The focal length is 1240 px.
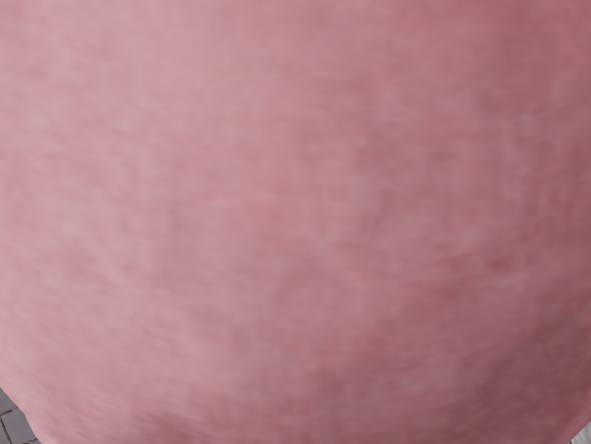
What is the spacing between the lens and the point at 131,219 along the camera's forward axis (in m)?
0.110

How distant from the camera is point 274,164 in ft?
0.338

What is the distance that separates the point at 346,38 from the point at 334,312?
0.076 feet

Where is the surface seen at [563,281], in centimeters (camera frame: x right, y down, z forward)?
(2.3, 0.5, 10.6)

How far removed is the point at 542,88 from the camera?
3.90 inches

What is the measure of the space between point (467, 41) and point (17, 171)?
45 mm

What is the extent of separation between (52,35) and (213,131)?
0.71 inches

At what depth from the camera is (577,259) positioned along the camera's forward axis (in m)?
0.105

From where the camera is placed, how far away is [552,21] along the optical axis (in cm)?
9.9

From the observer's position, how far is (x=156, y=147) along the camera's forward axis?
0.107 m

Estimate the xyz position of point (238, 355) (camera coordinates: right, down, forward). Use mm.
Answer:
(-5, 12, 111)

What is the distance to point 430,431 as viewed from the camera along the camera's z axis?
0.374ft

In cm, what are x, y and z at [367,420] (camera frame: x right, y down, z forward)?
(0.7, 1.8, 11.2)

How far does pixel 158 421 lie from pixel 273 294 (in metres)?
0.023

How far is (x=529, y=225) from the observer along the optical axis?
10.2 cm

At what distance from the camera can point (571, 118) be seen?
10.0 cm
